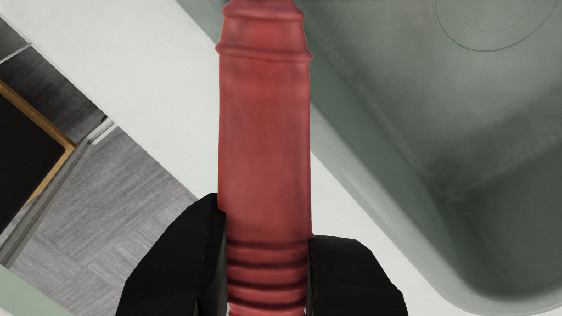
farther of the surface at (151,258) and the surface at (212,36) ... the surface at (212,36)
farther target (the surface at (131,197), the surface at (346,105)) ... the surface at (131,197)
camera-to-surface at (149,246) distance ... 101.3 centimetres
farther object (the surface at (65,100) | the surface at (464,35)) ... the surface at (65,100)
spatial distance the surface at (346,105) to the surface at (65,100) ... 76.7 centimetres
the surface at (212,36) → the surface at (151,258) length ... 8.4 centimetres
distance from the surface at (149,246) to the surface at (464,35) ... 90.3 centimetres
